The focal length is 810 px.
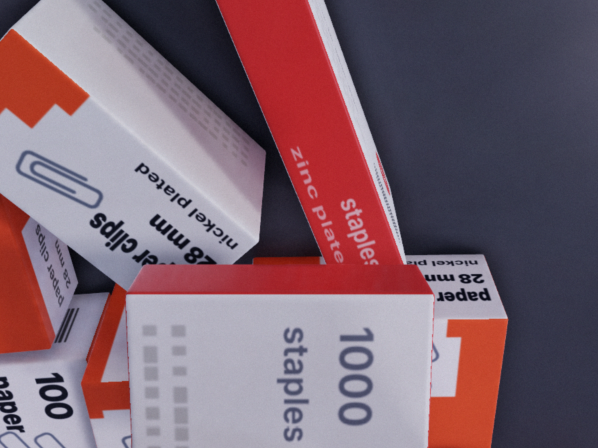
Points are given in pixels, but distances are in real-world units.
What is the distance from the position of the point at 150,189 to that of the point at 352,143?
3.4cm

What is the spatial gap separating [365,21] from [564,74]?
4.1cm

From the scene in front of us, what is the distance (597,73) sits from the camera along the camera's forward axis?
16.1cm

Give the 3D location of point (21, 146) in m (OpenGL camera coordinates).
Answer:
(-0.044, 0.012, -0.128)

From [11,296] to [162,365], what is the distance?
0.074 meters

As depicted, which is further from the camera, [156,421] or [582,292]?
[582,292]

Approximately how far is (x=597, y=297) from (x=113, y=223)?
4.50 inches

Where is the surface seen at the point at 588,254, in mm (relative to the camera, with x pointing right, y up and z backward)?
(65, -7, -182)

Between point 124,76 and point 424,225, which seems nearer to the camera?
point 124,76

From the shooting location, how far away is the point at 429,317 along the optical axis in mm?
95

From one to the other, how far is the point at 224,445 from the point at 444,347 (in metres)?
0.076

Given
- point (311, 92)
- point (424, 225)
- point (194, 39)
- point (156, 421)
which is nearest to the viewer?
point (156, 421)

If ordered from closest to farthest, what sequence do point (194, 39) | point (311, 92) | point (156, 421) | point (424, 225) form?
1. point (156, 421)
2. point (311, 92)
3. point (194, 39)
4. point (424, 225)

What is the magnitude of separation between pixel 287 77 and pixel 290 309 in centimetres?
4.3

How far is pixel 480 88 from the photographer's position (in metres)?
0.163

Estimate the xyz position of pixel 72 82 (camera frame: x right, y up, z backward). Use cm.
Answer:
(-3.5, 2.2, -12.3)

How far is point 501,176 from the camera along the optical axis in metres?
0.172

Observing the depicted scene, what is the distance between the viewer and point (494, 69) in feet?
0.527

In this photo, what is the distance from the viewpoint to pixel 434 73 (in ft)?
0.528

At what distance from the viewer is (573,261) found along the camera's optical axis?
18.3 centimetres

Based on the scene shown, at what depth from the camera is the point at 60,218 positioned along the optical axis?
0.135 metres

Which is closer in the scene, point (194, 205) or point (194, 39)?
point (194, 205)

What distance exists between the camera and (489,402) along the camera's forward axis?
0.171 metres
